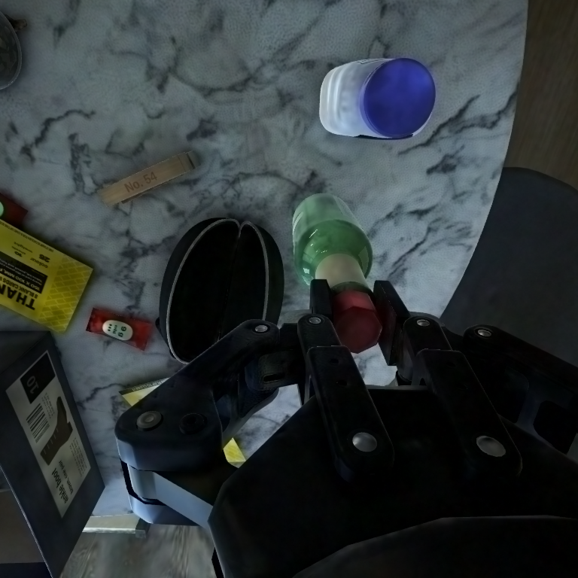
the surface at [437, 408]/the red sachet at [121, 327] closer to camera = the surface at [437, 408]
the green bottle at [339, 241] camera depth = 210 millimetres
foreground pick, the light tan block at [128, 189] vs the yellow packet at [42, 285] = the light tan block
more distant of the surface at [341, 525] / the surface at [409, 260] = the surface at [409, 260]
the surface at [48, 8] distance to camera = 295 millimetres
distance from camera to the surface at [515, 509] = 68 millimetres
